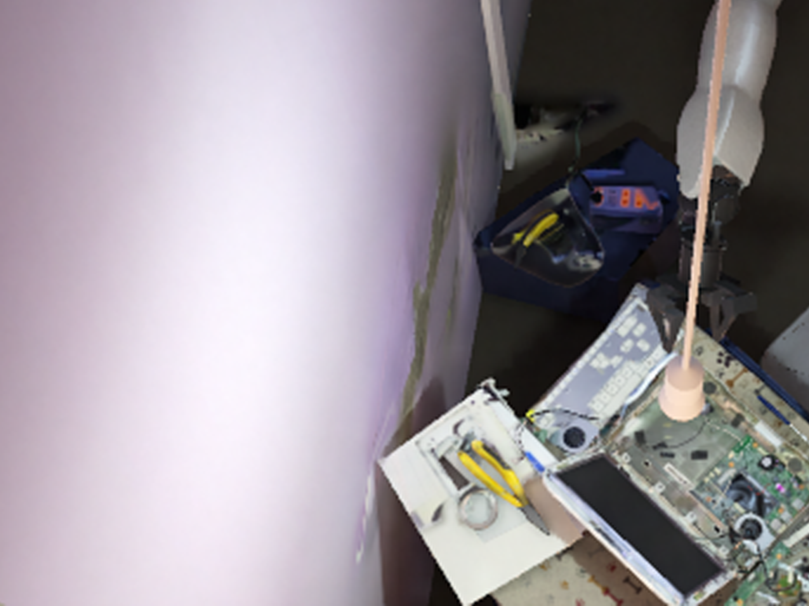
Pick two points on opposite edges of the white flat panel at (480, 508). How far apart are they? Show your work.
True span ≈ 25.0 cm
Endpoints: (425, 429), (524, 572)
Apparent span = √((524 − 425)² + (572 − 429)²) = 174 px
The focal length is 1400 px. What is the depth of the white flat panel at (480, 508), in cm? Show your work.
Depth = focal length × true span ÷ apparent span = 1400 × 25.0 ÷ 174 = 201.1 cm
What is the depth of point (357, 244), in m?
1.81
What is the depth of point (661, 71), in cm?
323.5
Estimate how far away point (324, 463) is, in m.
1.75
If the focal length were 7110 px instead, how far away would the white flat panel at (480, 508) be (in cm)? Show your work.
Depth = focal length × true span ÷ apparent span = 7110 × 25.0 ÷ 174 = 1021.6 cm
